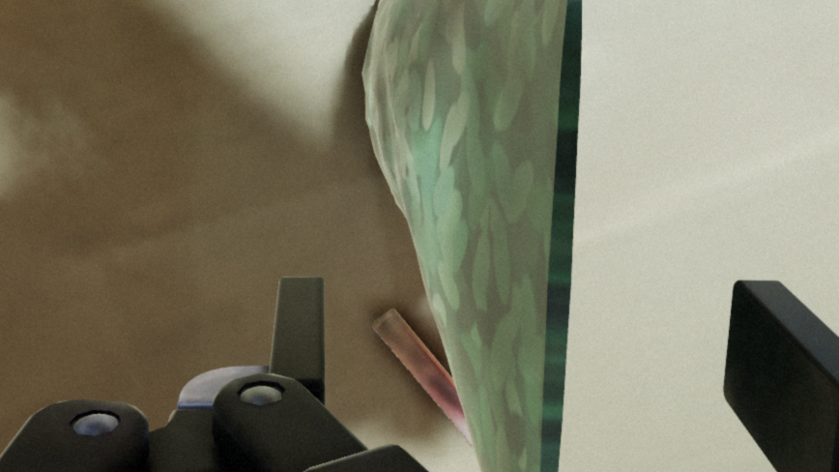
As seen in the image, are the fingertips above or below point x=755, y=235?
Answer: Below.
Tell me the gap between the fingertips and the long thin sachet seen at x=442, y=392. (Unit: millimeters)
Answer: 238
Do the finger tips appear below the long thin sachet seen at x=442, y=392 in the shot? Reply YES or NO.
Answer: NO.
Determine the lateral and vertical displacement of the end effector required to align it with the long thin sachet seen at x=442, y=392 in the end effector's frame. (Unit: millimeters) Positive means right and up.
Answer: (10, -122)
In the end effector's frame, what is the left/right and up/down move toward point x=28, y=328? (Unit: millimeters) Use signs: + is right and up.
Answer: (-154, -99)
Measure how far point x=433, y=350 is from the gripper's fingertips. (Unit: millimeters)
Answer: 236
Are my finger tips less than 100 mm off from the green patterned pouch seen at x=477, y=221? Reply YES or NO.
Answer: YES.
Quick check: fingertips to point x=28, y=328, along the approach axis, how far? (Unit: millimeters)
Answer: 212
